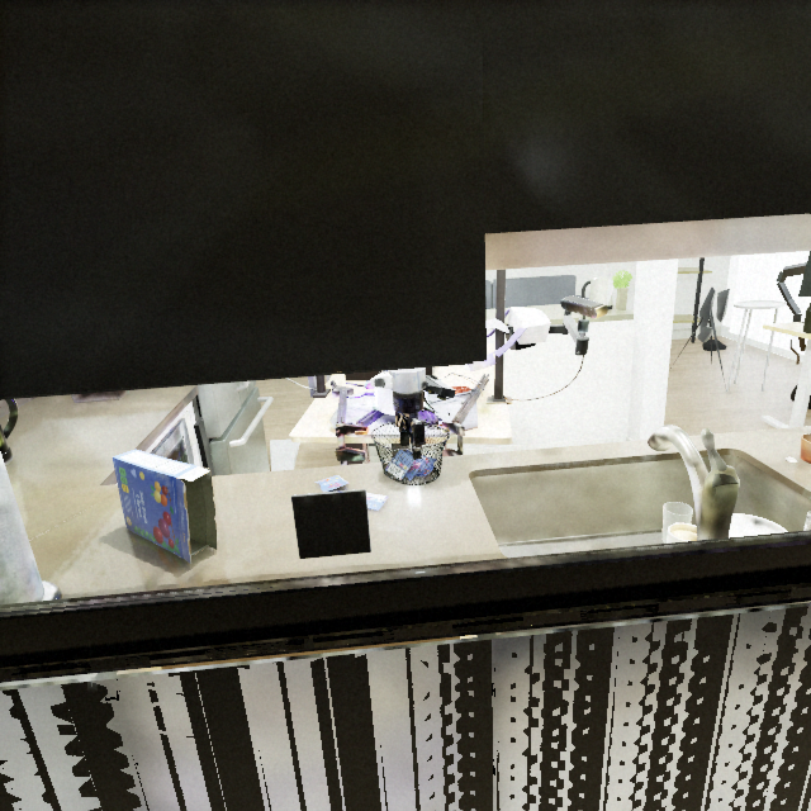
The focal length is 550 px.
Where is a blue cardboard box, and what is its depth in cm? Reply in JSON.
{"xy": [169, 494], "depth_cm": 107.5}
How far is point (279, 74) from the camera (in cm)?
60.5
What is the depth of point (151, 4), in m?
0.58
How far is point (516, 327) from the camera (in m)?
1.82
